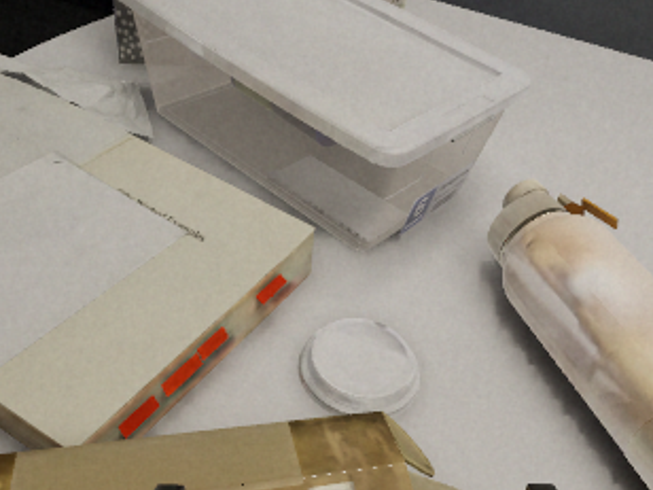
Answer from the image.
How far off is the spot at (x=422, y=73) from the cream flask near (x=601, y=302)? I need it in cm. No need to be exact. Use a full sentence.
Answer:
Measured in 3D, the distance from the cream flask near (x=601, y=302) to the spot at (x=422, y=73) is 25 cm.
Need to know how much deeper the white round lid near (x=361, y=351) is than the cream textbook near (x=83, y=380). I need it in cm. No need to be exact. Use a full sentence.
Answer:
Relative to the cream textbook near (x=83, y=380), the white round lid near (x=361, y=351) is further back by 7 cm.
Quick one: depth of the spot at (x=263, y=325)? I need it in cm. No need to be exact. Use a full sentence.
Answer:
The camera is separated from the spot at (x=263, y=325) by 47 cm.
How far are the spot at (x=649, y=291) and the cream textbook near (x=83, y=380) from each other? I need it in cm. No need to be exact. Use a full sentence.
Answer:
The 3D distance between the spot at (x=649, y=291) and the cream textbook near (x=83, y=380) comes to 36 cm.
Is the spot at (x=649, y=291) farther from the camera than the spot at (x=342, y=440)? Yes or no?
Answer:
yes
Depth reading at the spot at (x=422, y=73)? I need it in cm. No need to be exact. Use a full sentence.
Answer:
Relative to the camera, the spot at (x=422, y=73) sits at a depth of 56 cm.
